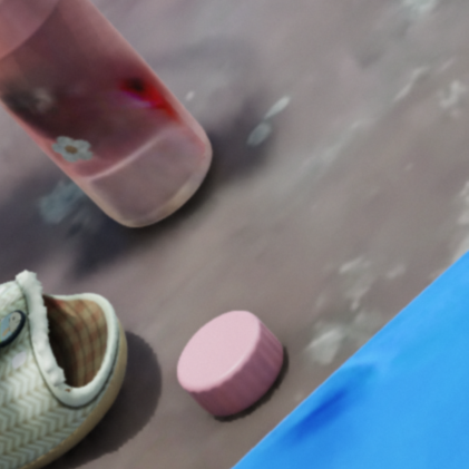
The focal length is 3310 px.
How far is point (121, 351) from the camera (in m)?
1.781
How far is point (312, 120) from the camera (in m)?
1.875
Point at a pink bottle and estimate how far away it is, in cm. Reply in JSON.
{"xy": [31, 64], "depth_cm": 183.3}
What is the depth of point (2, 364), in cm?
178.3
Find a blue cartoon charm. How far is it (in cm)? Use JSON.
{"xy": [10, 331], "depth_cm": 178.2}
